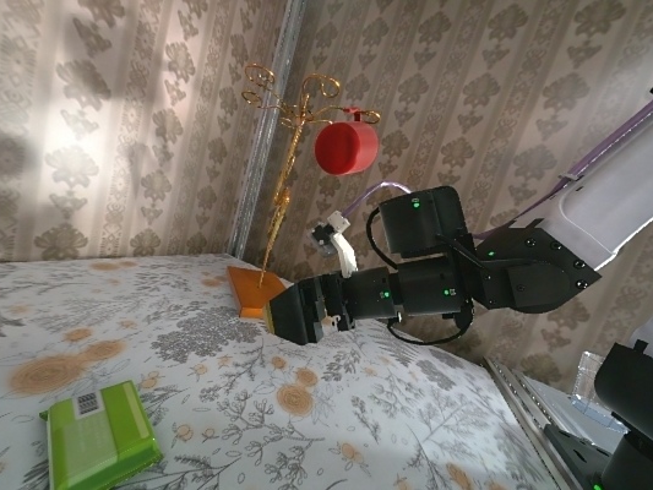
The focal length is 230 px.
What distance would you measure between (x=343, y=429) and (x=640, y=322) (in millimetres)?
605

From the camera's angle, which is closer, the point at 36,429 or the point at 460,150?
the point at 36,429

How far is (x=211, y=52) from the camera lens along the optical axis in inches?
19.97

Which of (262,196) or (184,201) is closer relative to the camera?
(184,201)

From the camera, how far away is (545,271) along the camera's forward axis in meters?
0.200

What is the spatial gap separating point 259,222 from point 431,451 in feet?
2.191

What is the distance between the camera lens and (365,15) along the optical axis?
63.7 cm

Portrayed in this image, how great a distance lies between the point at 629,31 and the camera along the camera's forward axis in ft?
1.611

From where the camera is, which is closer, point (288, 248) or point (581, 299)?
point (581, 299)

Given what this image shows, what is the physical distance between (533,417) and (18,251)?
830mm

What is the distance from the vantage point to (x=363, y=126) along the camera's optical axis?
359 mm

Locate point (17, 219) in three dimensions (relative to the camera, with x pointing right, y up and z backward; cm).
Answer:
(-47.8, 3.9, -30.0)

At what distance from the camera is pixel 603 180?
0.213 m

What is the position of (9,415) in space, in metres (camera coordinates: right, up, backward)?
(-0.222, -0.119, -0.135)

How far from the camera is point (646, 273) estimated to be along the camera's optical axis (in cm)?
48.6

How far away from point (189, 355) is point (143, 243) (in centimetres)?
38.3

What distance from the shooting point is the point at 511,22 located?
0.543 meters
